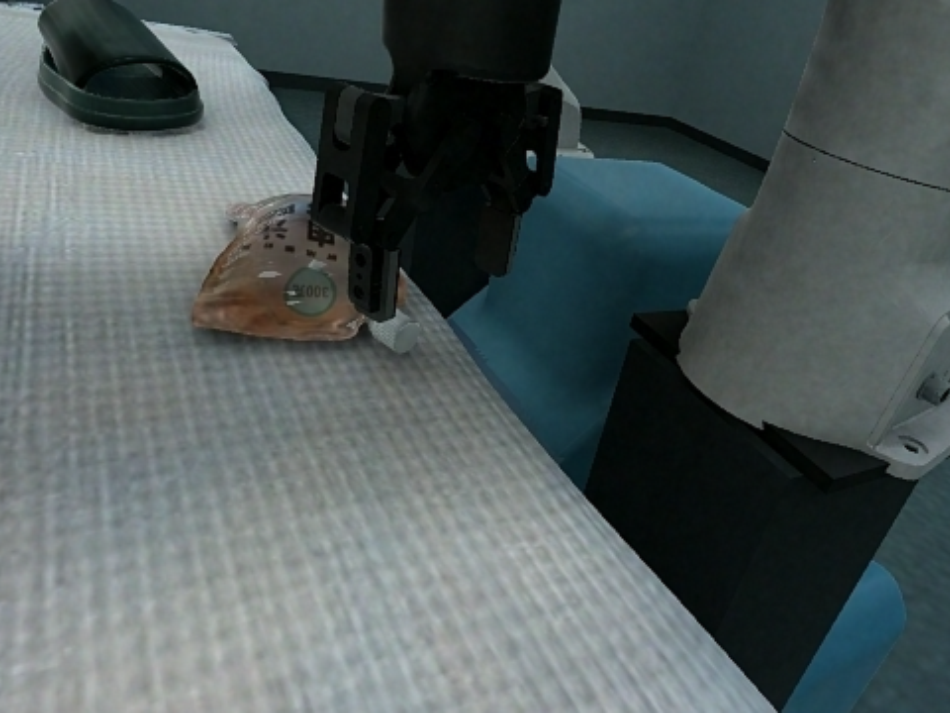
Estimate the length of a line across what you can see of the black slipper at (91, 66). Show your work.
Actual size ~ 12.3 cm
Edge pixels: (37, 66), (183, 66)
Size in the image = 183 - 37 = 146 px
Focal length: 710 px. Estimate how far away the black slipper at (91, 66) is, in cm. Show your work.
Distance from the camera = focal length * actual size / size in the image = 710 * 12.3 / 146 = 59.8 cm
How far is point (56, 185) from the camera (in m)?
0.456
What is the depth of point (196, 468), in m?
0.268
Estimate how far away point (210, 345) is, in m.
0.339
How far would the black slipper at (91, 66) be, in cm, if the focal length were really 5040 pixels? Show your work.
Distance from the camera = focal length * actual size / size in the image = 5040 * 12.3 / 146 = 424.6 cm
